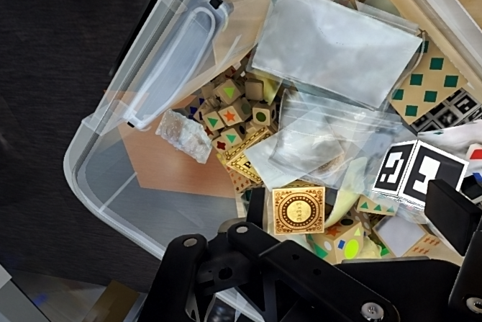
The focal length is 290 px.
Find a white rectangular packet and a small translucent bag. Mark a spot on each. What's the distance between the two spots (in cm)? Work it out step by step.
White rectangular packet: at (362, 47), depth ≈ 22.6 cm
Small translucent bag: at (183, 135), depth ≈ 29.4 cm
Offset in the image plane ≈ 17.4 cm
Depth offset = 29.4 − 22.6 = 6.8 cm
Total distance = √(offset in the image plane² + depth offset²) = √(17.4² + 6.8²) = 18.7 cm
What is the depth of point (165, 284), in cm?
8.6
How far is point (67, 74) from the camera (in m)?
1.385
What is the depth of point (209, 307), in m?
0.108
